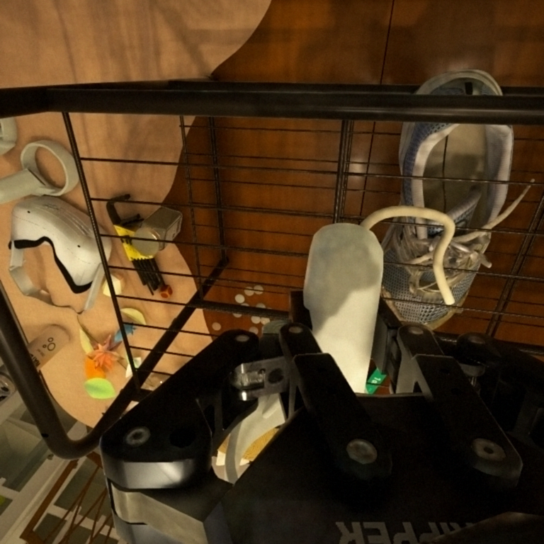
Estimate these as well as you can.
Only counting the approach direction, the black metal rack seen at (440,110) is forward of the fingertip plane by 4.8 cm.
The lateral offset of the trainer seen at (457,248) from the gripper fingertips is 12.0 cm to the right.
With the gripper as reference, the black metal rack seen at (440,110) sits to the right.
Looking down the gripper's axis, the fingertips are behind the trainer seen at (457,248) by 11.4 cm.
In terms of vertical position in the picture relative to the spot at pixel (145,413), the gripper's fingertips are further up.
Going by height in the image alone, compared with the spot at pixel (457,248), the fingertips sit lower.
